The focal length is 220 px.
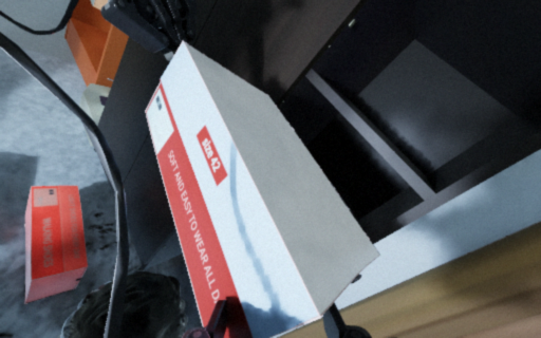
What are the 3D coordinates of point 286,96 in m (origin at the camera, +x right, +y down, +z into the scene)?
(0.034, -0.150, 0.447)

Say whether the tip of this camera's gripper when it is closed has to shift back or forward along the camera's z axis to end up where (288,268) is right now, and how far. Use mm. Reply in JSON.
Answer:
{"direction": "back", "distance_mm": 36}

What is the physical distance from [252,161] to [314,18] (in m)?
0.351

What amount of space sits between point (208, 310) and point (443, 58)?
0.731 m

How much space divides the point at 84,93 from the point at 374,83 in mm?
1334

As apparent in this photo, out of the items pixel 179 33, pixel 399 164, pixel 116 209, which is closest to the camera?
pixel 116 209

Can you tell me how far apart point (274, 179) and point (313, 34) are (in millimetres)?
335

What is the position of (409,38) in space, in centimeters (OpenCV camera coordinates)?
(36.2, -34.0, 56.0)

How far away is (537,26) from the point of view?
275 millimetres

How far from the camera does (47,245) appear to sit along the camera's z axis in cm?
58.8

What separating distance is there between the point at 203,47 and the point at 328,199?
0.523 m

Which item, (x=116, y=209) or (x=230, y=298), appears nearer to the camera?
(x=116, y=209)

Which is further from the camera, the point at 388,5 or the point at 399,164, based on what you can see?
the point at 388,5

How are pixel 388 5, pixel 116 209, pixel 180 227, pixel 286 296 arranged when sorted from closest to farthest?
pixel 116 209
pixel 286 296
pixel 180 227
pixel 388 5

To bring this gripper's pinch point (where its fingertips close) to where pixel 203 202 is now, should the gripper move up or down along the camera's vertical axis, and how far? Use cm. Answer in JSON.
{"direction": "up", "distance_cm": 7.7}

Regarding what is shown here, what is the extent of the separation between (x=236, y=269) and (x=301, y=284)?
0.182 feet

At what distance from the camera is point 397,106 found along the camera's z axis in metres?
0.612

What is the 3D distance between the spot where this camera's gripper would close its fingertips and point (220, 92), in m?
0.206

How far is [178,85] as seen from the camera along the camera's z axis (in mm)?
245

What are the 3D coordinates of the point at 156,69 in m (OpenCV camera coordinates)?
(-0.358, -0.314, 0.677)

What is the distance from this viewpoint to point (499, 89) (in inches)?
18.07

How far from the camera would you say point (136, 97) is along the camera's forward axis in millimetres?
756

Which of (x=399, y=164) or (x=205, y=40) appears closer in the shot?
(x=399, y=164)

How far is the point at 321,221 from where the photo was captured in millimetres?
199

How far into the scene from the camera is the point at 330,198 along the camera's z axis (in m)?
0.255

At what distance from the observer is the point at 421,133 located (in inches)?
23.07

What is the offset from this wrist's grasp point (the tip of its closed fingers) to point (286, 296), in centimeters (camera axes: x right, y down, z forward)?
(0.7, -2.9, -3.7)
